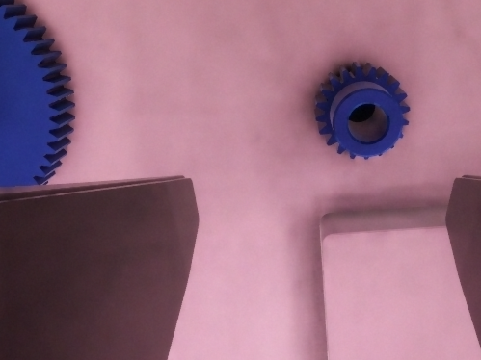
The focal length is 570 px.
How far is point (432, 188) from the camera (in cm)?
14.9
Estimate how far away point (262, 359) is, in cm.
16.2
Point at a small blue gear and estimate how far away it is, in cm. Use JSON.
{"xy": [389, 103], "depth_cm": 12.2}
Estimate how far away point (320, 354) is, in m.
0.16
